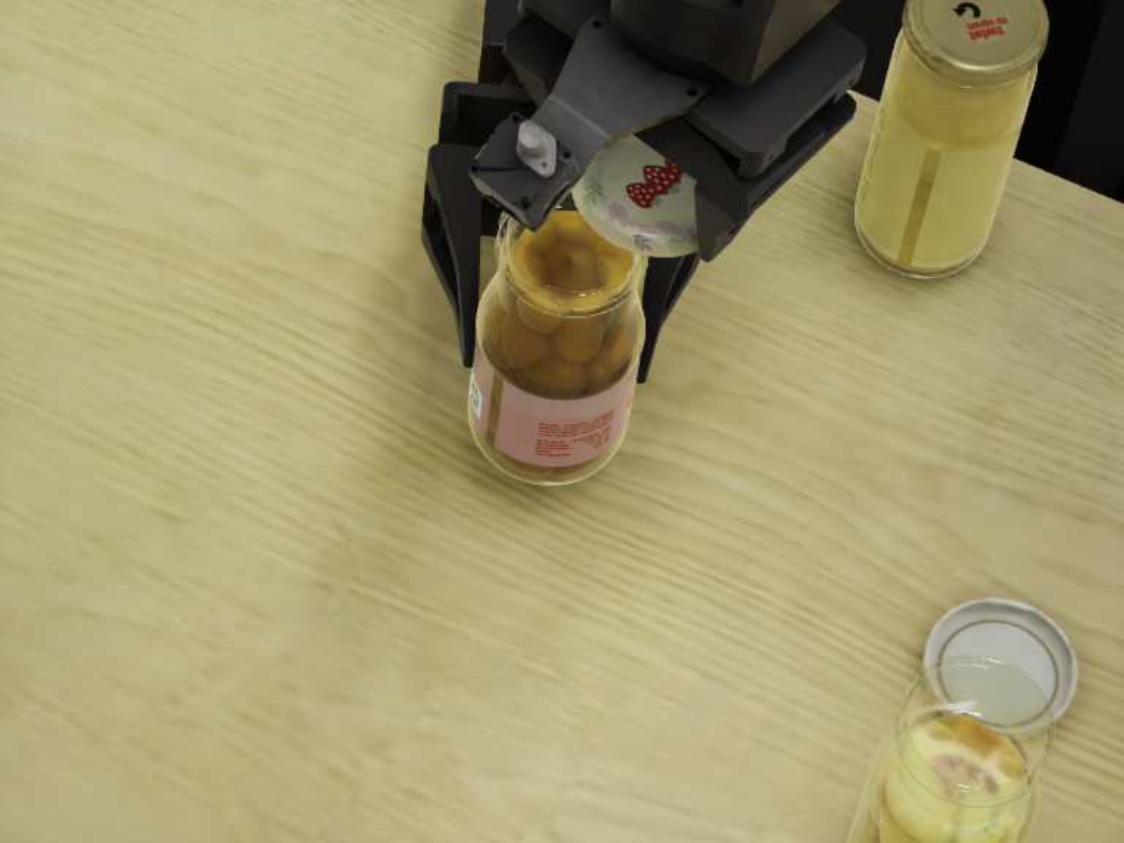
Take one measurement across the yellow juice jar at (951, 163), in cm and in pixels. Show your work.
Physical span ≈ 5.6 cm
Edges: (869, 142), (1005, 178)
Span in the image = √((1005 - 869)² + (178 - 142)²) = 141 px
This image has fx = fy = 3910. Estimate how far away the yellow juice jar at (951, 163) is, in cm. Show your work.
Depth = focal length · physical span / span in the image = 3910 · 5.6 / 141 = 155.3 cm
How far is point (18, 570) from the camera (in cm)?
148.7
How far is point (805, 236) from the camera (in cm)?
160.1
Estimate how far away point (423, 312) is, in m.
1.566
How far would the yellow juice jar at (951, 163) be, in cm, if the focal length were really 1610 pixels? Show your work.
Depth = focal length · physical span / span in the image = 1610 · 5.6 / 141 = 63.9 cm
